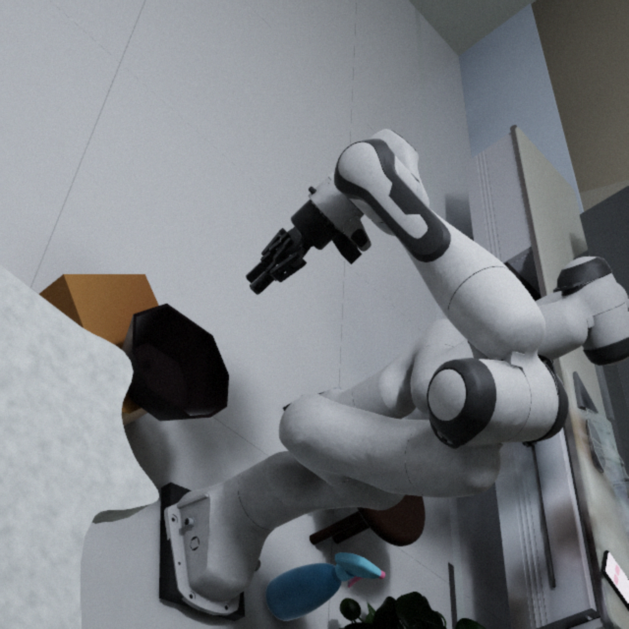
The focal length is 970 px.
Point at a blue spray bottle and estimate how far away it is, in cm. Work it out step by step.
Position in the image: (288, 591)
Edges: (293, 568), (312, 611)
Span in the image = sqrt((312 - 293)^2 + (611 - 568)^2) = 47 px
True span ≈ 8.2 cm
Distance = focal length * true span / span in the image = 970 * 8.2 / 47 = 169.2 cm
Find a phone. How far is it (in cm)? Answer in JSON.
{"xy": [609, 573], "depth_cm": 200.2}
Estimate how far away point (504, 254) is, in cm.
287.0
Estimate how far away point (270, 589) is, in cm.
177.5
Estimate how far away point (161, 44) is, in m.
2.490
